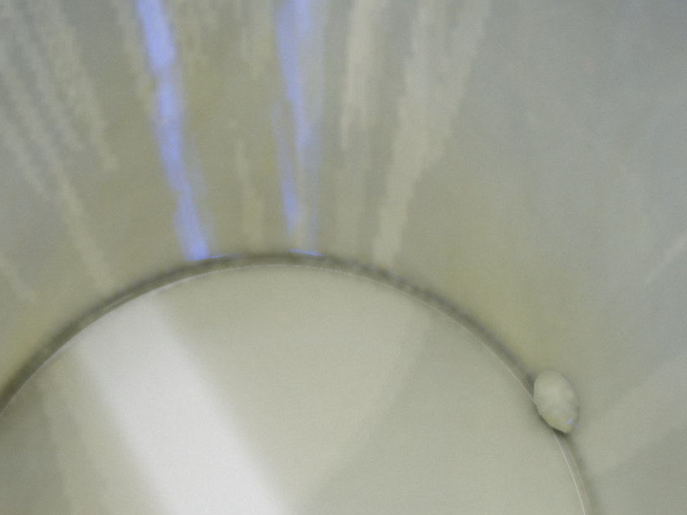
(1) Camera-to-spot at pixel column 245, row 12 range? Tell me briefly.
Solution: 0.089 meters, roughly.
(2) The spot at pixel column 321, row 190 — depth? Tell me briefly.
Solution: It's 0.111 meters away.
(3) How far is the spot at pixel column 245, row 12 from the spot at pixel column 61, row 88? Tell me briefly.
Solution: roughly 0.019 meters
